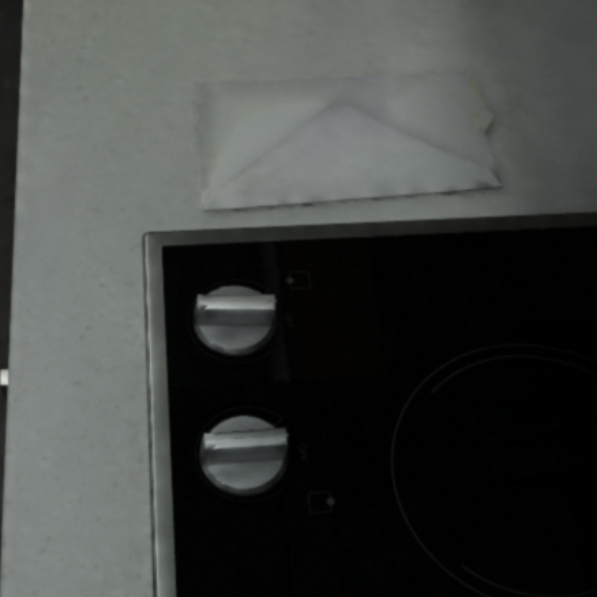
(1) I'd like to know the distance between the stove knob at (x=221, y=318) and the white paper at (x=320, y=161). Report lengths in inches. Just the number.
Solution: 4.9
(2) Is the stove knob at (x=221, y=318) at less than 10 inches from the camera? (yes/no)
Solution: No
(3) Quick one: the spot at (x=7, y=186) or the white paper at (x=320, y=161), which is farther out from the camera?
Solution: spot at (x=7, y=186)
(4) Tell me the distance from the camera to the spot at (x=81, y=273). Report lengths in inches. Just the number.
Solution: 23.9
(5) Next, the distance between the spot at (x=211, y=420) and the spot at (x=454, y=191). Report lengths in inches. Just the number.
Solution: 7.8
